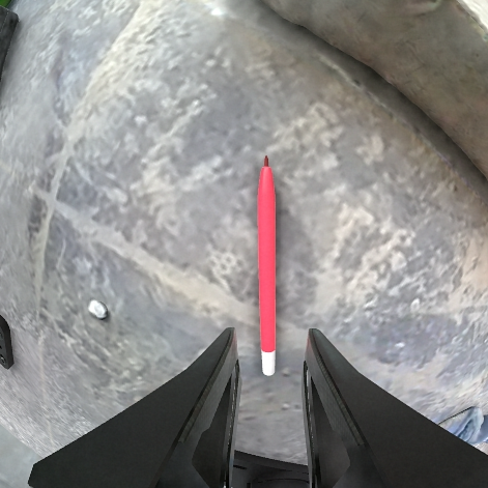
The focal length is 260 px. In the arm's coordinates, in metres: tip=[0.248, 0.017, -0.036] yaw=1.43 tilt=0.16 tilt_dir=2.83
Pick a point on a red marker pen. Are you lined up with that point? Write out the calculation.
Red marker pen: at (266, 228)
Spot straight below the gripper: (267, 292)
Gap right in the image ≈ -0.001 m
Gap up in the image ≈ 0.034 m
Image right, in the arm's axes = (cos(yaw), sin(yaw)) = (cos(1.43), sin(1.43)) = (0.140, 0.990)
Image up, in the arm's axes = (-sin(yaw), cos(yaw)) = (-0.990, 0.140)
Move = gap right × image right + gap up × image up = -0.001 × (0.140, 0.990) + 0.034 × (-0.990, 0.140) = (-0.034, 0.004) m
Goal = tip + move = (0.248, 0.017) + (-0.034, 0.004) = (0.214, 0.021) m
Length of the move = √((-0.034)² + 0.004²) = 0.034 m
Lined up (within 0.02 m)? 0.034 ≥ 0.02, so no
